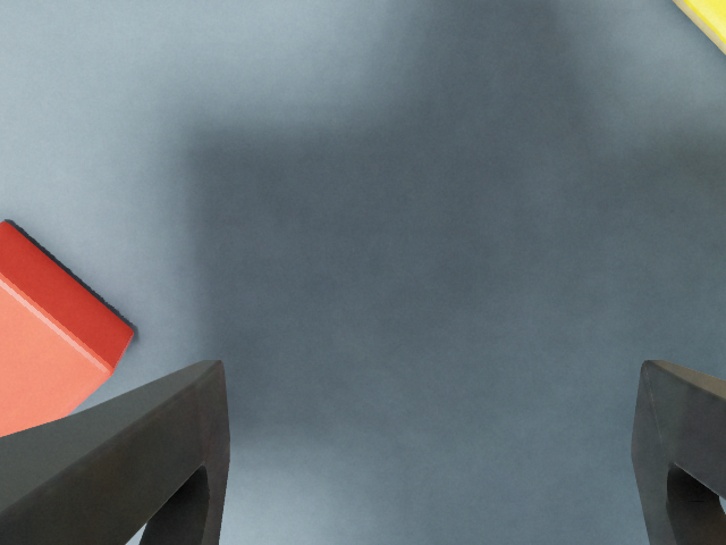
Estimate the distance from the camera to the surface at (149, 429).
84 mm
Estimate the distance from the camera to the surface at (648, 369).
113 mm
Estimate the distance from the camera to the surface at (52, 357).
157 mm
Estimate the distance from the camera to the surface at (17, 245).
160 mm
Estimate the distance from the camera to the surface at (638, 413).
117 mm
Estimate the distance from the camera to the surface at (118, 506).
76 mm
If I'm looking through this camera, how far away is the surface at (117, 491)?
76 mm
